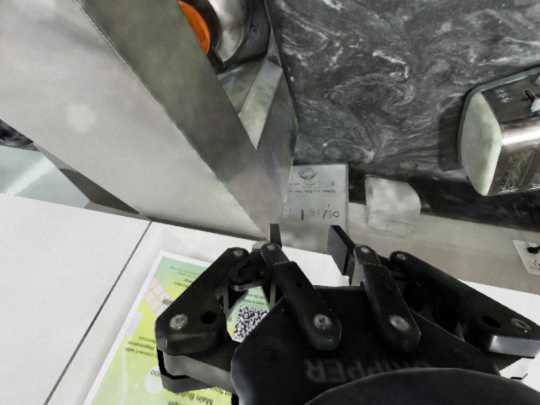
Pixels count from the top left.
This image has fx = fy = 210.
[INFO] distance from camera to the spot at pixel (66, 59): 161 millimetres.
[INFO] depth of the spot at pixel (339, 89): 563 millimetres.
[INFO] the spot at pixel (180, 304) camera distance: 78 millimetres.
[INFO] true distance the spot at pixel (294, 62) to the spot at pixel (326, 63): 82 millimetres.
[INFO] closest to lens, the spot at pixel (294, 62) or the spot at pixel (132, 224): The spot at pixel (132, 224).
